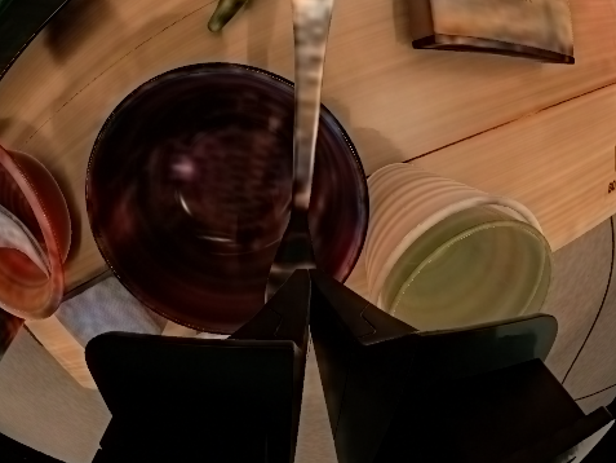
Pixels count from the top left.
Need depth of point (x=61, y=22) from the camera.
0.139m
For this image, determine the depth of the block eraser at (x=496, y=22).
0.132m
Which is further into the scene, point (x=8, y=442) or point (x=75, y=215)?
point (x=75, y=215)
distance from the block eraser at (x=496, y=22) to point (x=8, y=442)?
0.255m
Estimate the real-world distance between point (x=75, y=215) and point (x=550, y=31).
0.384m
